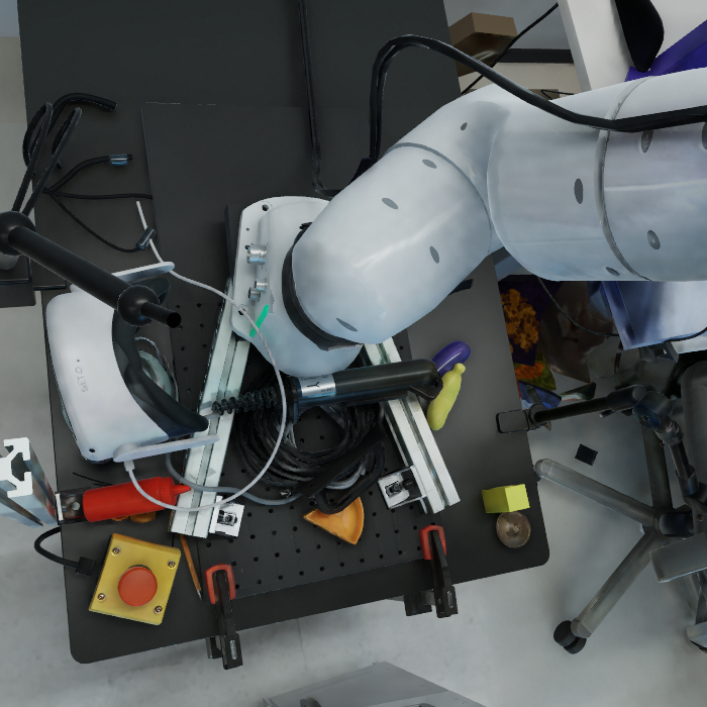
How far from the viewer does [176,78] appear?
3.146 feet

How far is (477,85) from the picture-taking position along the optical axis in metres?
2.031

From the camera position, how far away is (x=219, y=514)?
0.816 meters

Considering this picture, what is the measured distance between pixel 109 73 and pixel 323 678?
4.042 ft

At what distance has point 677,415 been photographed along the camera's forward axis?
202.1 centimetres

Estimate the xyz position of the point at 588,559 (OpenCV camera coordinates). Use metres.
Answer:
(0.583, 0.510, 1.829)

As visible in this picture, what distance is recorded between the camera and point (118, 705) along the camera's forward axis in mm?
1411

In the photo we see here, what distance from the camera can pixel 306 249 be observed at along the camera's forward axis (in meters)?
0.504

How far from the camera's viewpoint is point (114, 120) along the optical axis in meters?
0.918

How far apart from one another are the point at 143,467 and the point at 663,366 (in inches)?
60.75

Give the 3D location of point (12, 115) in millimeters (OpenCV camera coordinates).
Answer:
(-730, -509, 1584)

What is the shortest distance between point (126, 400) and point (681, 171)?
535mm

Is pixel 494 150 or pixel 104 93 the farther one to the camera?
pixel 104 93

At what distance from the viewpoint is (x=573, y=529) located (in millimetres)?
1833

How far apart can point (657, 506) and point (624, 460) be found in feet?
0.593

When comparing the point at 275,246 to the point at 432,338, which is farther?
the point at 432,338
